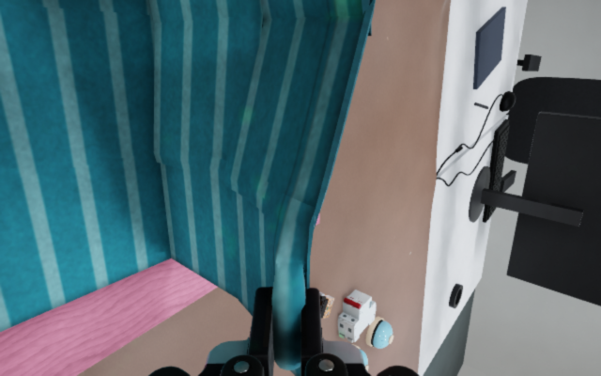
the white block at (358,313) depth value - 0.70 meters.
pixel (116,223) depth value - 0.23 meters.
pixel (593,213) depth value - 1.17 meters.
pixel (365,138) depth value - 0.65 meters.
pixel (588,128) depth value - 1.10 meters.
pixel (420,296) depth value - 1.09 meters.
